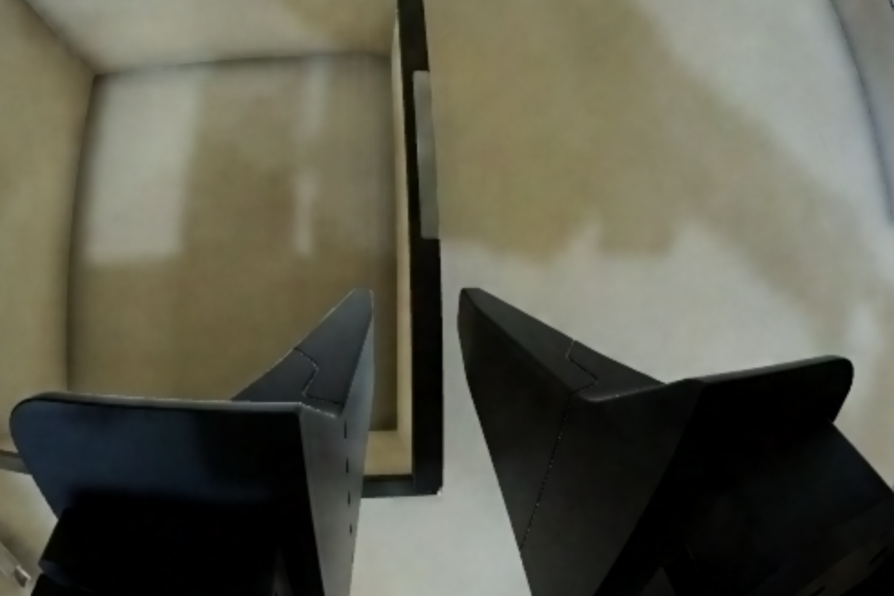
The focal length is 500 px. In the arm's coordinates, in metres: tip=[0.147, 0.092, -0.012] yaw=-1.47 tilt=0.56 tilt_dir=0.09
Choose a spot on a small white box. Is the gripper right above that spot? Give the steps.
Small white box: pixel (889, 80)
Spot straight below the gripper: (394, 318)
Error right in the picture ~ 0.326 m
Error up in the picture ~ 0.133 m
Picture right, in the arm's axes = (cos(yaw), sin(yaw)) = (cos(-1.47), sin(-1.47)) = (0.101, -0.995)
Picture up, in the arm's axes = (-sin(yaw), cos(yaw)) = (0.995, 0.101)
Move = error right * picture right + error up * picture up = 0.326 * (0.101, -0.995) + 0.133 * (0.995, 0.101) = (0.165, -0.311) m
Goal = tip + move = (0.147, 0.092) + (0.165, -0.311) = (0.312, -0.219) m
Distance to move = sqrt(0.165**2 + (-0.311)**2) = 0.352 m
Lined up (within 0.02 m)? 0.352 >= 0.02, so no
